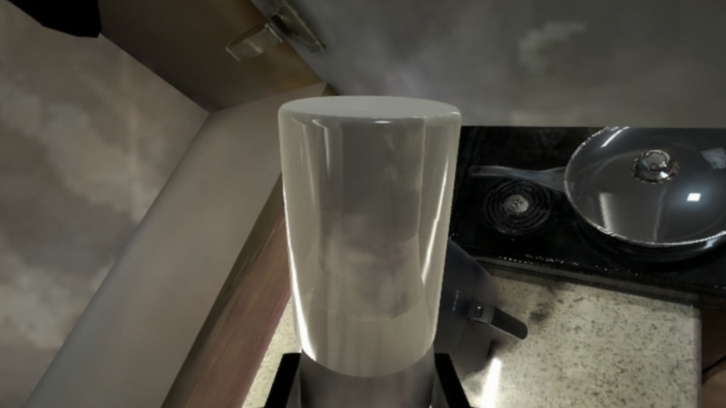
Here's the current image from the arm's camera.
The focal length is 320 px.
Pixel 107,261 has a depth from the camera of 417 millimeters.
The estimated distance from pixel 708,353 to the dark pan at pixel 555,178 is 624 millimeters.
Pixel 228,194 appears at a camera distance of 320 millimeters.
